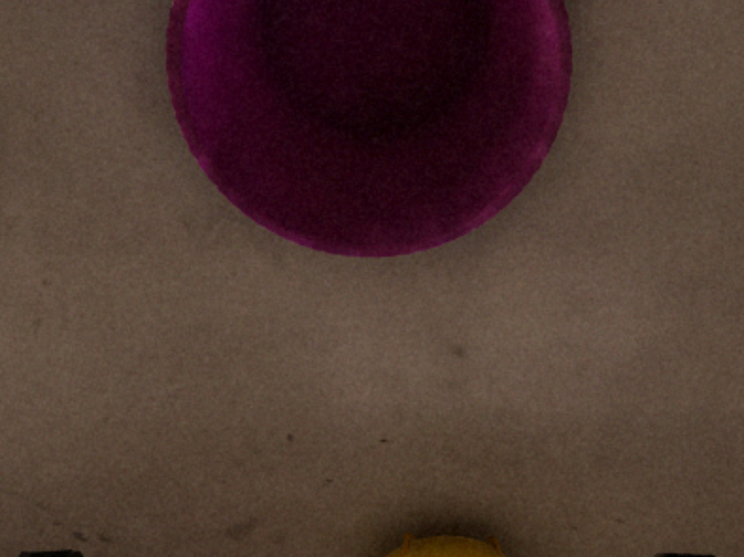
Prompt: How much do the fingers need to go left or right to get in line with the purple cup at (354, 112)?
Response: 0.3 cm left

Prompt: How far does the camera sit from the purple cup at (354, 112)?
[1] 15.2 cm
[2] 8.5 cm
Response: 1

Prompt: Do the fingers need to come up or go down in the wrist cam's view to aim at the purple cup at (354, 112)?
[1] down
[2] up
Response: 2

